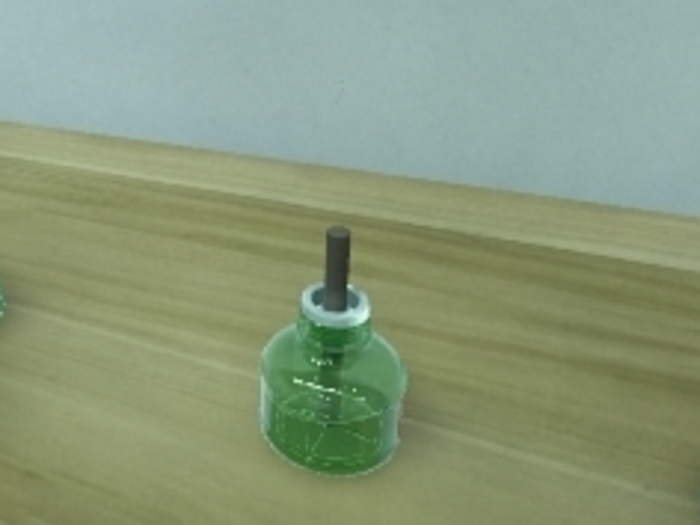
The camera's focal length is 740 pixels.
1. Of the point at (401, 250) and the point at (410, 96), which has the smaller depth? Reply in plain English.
The point at (401, 250), it seems.
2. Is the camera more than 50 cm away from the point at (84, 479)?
No.
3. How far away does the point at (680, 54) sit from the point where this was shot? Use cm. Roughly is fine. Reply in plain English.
Its depth is about 39 cm.
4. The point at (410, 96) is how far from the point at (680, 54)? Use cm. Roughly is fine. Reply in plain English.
Around 12 cm.
